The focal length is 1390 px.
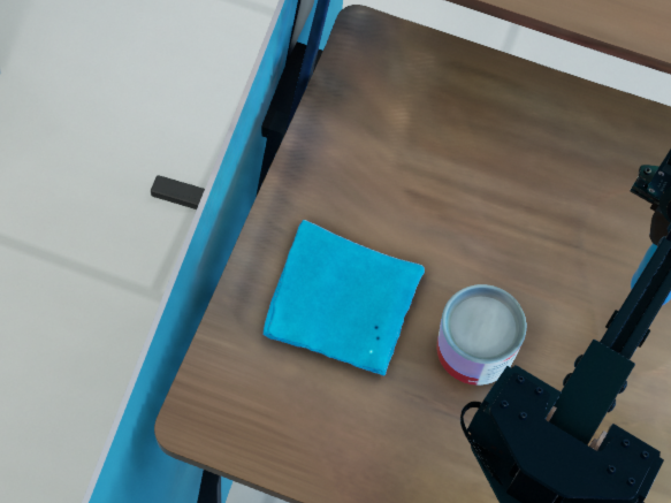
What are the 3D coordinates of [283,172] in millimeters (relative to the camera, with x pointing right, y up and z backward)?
(-45, 69, -1198)

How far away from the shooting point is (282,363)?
112.3 cm

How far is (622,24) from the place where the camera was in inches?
44.08

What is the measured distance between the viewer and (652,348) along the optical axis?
3.738 feet

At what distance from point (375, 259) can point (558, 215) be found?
167mm

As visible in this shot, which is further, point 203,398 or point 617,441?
point 203,398

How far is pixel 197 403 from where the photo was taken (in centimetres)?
110.6

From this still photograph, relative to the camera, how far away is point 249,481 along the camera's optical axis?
1.081 m

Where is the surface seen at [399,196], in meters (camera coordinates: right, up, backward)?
(0.055, 0.047, -1.191)

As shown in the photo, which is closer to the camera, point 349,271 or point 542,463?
point 542,463

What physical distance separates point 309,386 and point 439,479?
127 mm

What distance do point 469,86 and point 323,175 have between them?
0.520ft

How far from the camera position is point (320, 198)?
1188mm

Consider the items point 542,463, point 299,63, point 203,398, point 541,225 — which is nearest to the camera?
point 542,463

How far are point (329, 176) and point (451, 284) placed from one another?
0.143 meters

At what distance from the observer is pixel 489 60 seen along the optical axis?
49.33 inches

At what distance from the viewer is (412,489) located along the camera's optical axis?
108.2 centimetres
